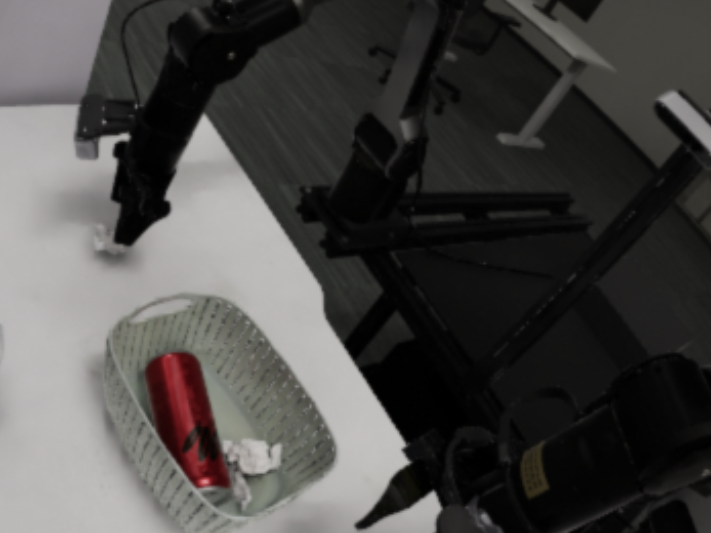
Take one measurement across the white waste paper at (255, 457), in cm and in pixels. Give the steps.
Actual span: about 4.8 cm
Edges: (227, 457), (280, 457)
Span in the image = 280 - 227 = 53 px
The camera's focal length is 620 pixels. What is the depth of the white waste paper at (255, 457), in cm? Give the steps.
Distance = focal length * actual span / span in the image = 620 * 4.8 / 53 = 56.2 cm
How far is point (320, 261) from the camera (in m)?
2.08
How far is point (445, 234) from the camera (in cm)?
100.6
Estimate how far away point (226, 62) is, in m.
0.53
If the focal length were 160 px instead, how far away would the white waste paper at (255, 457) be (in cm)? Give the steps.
Distance = focal length * actual span / span in the image = 160 * 4.8 / 53 = 14.5 cm
